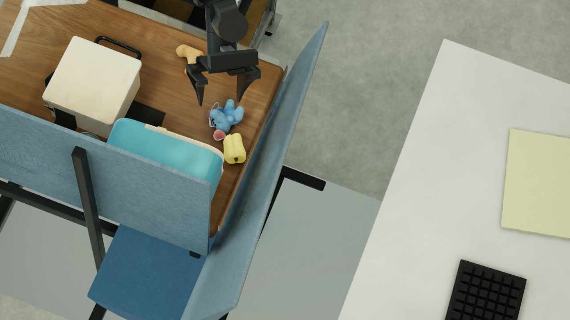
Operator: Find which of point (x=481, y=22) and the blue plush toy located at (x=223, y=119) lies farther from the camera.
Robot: Point (x=481, y=22)
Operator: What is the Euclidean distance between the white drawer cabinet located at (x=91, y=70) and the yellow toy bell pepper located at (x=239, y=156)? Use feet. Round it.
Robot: About 1 foot
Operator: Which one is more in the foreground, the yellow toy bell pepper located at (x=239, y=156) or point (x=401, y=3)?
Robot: The yellow toy bell pepper located at (x=239, y=156)
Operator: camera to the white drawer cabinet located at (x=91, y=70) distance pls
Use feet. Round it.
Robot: About 8 feet
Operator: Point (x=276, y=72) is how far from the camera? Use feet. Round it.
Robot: About 9 feet
